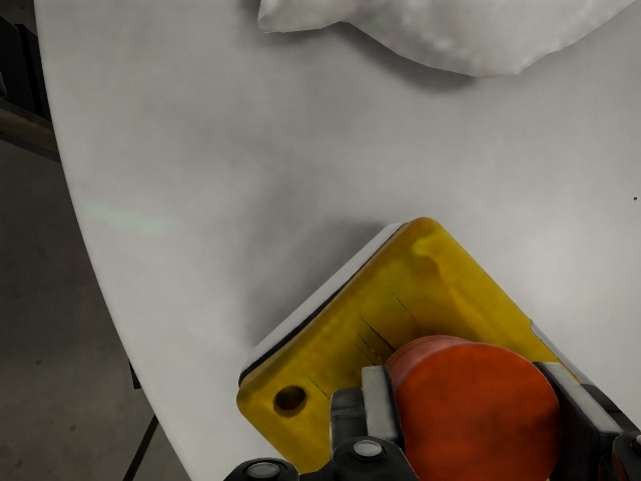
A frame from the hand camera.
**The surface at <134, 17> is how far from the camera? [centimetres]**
The camera is 26.0 centimetres from the surface at <134, 17>.

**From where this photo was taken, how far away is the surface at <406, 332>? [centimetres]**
That's 17.9 centimetres.

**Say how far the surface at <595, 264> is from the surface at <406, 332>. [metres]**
Around 0.114 metres.

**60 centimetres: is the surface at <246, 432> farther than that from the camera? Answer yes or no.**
No.

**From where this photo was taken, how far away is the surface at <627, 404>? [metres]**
The camera is 0.255 metres from the surface at <627, 404>.

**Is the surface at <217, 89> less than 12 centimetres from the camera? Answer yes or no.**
No.

